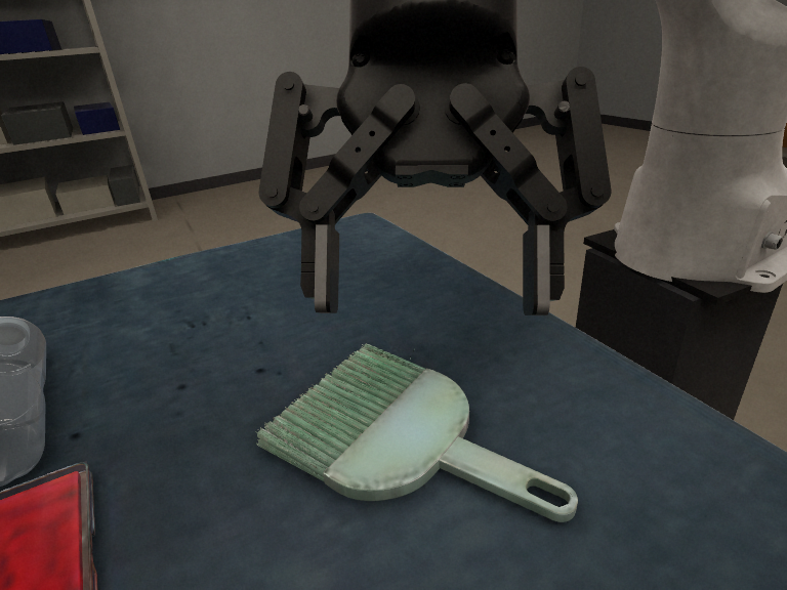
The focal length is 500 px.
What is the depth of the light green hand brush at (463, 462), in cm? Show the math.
True size ≈ 19.4 cm
Endpoints: (300, 397), (576, 508)
Size in pixels = √((576 - 300)² + (508 - 397)²) = 297 px
Depth = focal length · true size / size in pixels = 500 · 19.4 / 297 = 32.7 cm
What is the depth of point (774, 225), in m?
0.48
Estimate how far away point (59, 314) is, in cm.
51.8
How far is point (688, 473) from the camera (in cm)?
29.8
